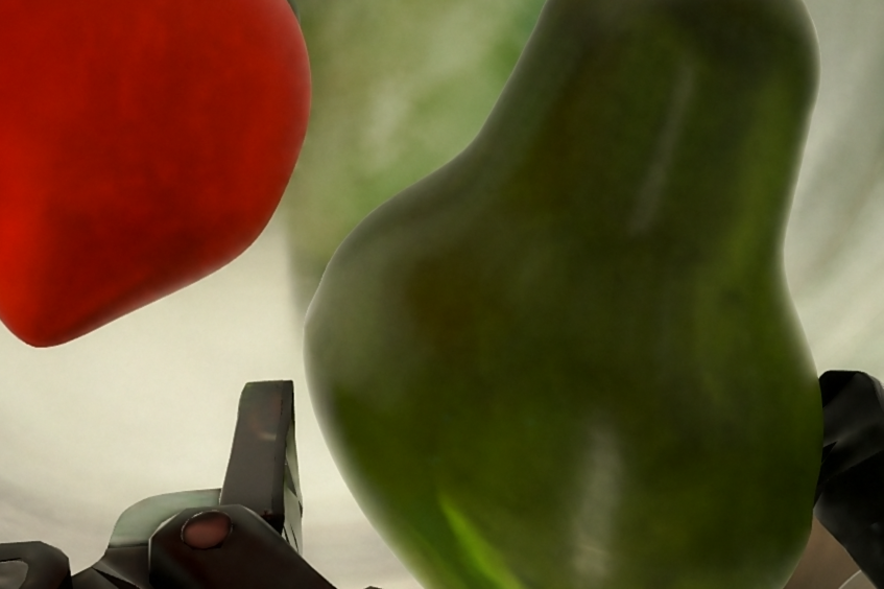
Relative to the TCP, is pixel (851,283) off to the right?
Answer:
yes
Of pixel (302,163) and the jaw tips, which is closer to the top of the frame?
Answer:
pixel (302,163)
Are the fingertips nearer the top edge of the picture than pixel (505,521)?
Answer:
yes
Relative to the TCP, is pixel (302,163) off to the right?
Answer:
no
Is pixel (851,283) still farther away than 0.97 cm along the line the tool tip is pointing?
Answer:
yes
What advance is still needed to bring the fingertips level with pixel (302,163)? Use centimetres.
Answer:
0.6 cm
